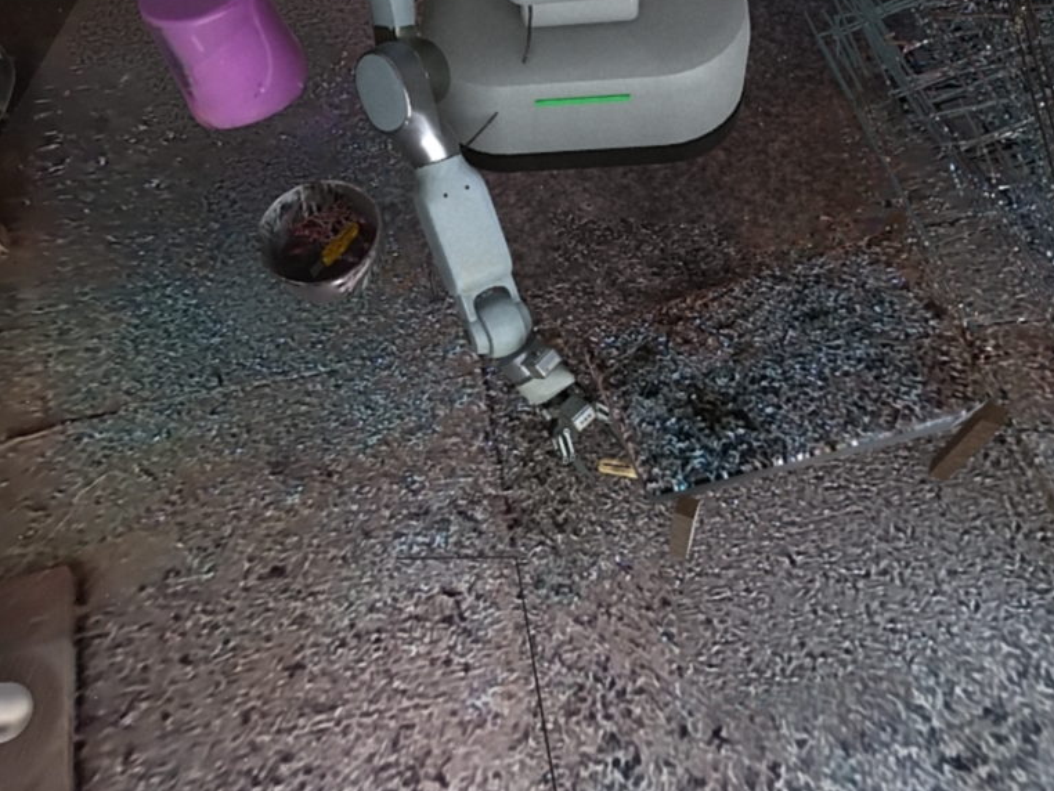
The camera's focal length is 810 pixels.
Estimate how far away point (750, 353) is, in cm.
112.0
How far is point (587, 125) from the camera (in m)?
1.408
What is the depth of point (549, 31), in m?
1.350
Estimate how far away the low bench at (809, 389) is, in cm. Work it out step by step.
Real size ≈ 47.9 cm
Edges: (626, 450), (961, 340)
Apparent size = √((961 − 626)² + (450 − 340)²) = 353 px
Distance from the camera = focal length × real size / apparent size = 810 × 47.9 / 353 = 109.9 cm
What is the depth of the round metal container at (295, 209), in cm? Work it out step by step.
Real size ≈ 22.9 cm
Edges: (257, 255), (382, 230)
Apparent size = √((382 − 257)² + (255 − 230)²) = 127 px
Distance from the camera = focal length × real size / apparent size = 810 × 22.9 / 127 = 146.1 cm
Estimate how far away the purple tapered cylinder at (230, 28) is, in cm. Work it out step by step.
Real size ≈ 24.4 cm
Edges: (166, 62), (276, 5)
Apparent size = √((276 − 166)² + (62 − 5)²) = 124 px
Distance from the camera = focal length × real size / apparent size = 810 × 24.4 / 124 = 159.4 cm
